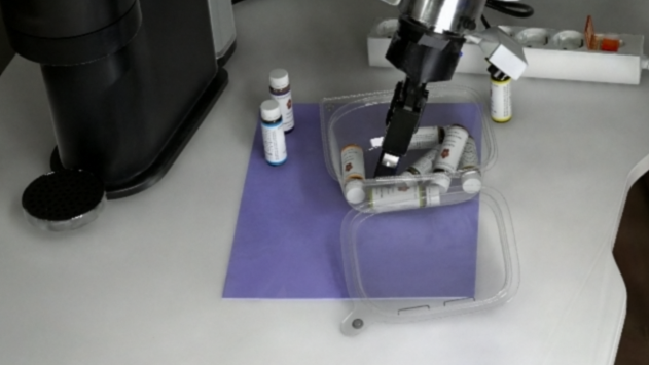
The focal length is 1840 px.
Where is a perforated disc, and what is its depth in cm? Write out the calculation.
Position in the image: (78, 191)
Endpoints: (23, 211), (104, 189)
Apparent size = sqrt((104 - 23)**2 + (211 - 189)**2) = 84 px
Physical size ~ 8.9 cm
Depth = focal length * physical size / apparent size = 1840 * 8.9 / 84 = 195.0 cm
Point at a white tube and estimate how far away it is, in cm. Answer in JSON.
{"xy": [278, 146], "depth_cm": 202.3}
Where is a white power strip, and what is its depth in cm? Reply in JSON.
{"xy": [550, 58], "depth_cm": 211.9}
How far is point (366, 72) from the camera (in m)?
2.173
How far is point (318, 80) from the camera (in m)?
2.167
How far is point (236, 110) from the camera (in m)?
2.132
